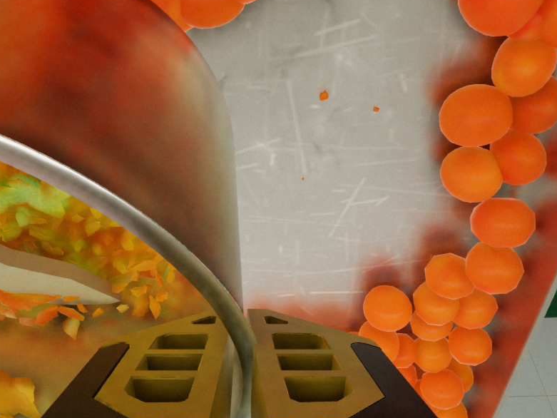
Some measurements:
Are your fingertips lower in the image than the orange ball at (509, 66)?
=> yes
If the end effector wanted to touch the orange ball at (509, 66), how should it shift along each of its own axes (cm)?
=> 11.6 cm right; 3.7 cm up; 12.9 cm forward
